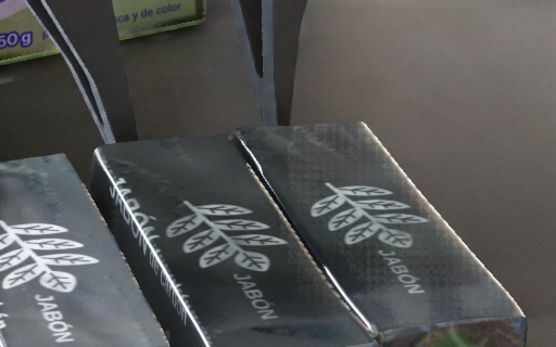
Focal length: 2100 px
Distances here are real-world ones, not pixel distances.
How far apart, point to point, are pixel 364,22 and pixel 216,56?
approx. 6.7 cm

What's the depth to pixel 394,307?
approx. 45.2 cm

whats closer to the camera pixel 216,56 or pixel 324,310
pixel 324,310

For pixel 8,168 and pixel 413,59, whose distance to the camera is larger?
pixel 413,59

Give me the range from the camera to pixel 106,13.
approx. 51.3 cm

So how far away from us is pixel 364,22 in this picture?
approx. 76.1 cm

How far would I have to move to get from pixel 106,13 to pixel 324,310 in a straight line?
approx. 10.6 cm

